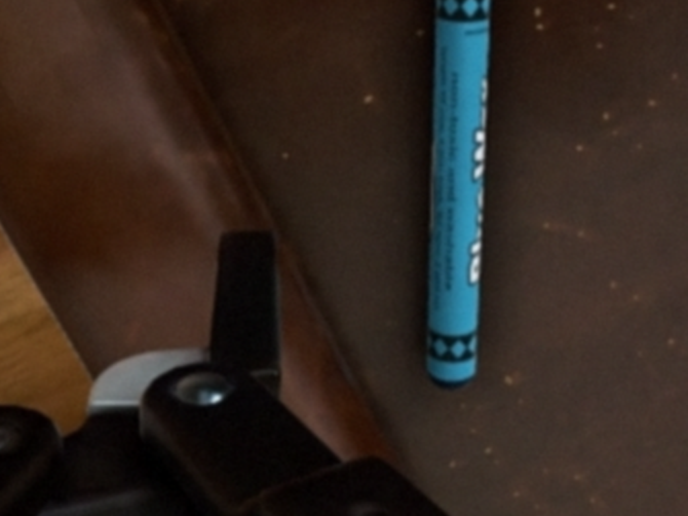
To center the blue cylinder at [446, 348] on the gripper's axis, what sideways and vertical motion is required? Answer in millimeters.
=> 2 millimeters left; 33 millimeters down.
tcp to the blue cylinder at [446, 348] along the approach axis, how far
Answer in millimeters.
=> 39 millimeters.
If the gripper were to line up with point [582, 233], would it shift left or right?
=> Right.
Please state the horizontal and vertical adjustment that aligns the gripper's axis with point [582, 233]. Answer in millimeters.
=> 23 millimeters right; 16 millimeters down.
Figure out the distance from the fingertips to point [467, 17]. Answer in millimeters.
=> 47 millimeters.
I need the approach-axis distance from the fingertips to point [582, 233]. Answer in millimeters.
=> 48 millimeters.
